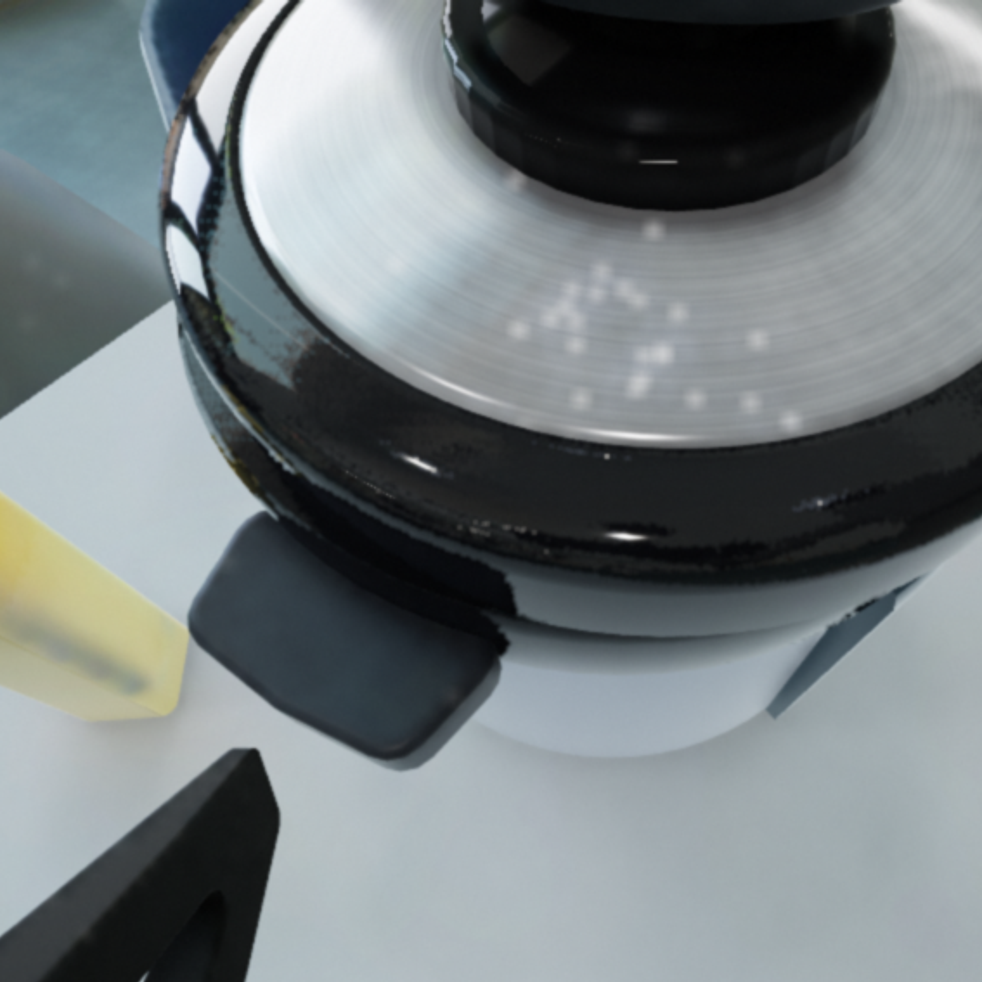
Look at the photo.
Distance between end-effector fingertips and the surface at column 740, row 444 (inches)? Leave out the unit.
2.9
Distance between end-effector fingertips and the yellow bottle at column 4, row 612 (inches)? Leave out the unit.
10.0
Distance between end-effector fingertips and the surface at column 359, row 724 (inches)? Leave out the unit.
4.1
Distance between end-effector fingertips and the surface at column 562, row 562 (inches)? Leave out the unit.
2.2
